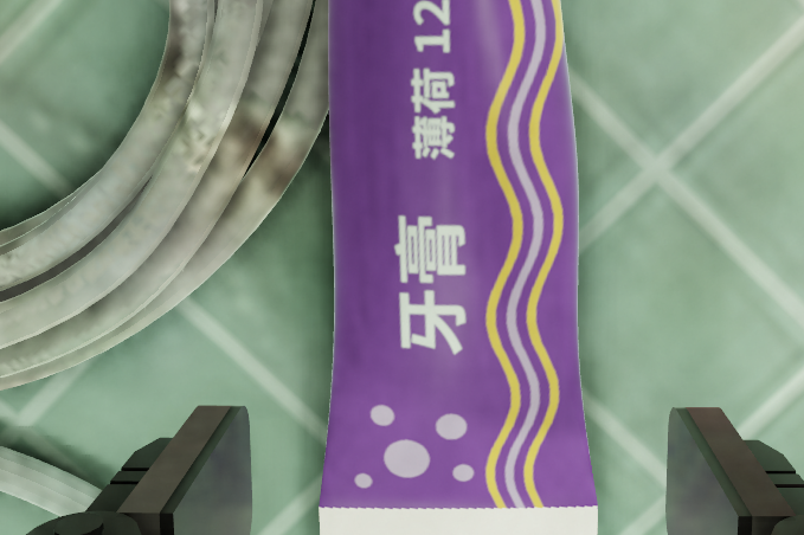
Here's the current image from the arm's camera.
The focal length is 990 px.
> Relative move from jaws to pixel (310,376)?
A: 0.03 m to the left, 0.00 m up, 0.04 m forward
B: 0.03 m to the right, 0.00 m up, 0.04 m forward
A
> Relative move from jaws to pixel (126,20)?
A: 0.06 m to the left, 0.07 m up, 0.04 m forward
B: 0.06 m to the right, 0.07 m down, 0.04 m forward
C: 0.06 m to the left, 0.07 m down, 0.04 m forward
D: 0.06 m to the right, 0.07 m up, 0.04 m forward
A
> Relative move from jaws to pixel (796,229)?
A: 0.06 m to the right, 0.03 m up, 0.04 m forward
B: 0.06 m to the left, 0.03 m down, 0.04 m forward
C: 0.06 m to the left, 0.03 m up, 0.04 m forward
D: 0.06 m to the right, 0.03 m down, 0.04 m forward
A
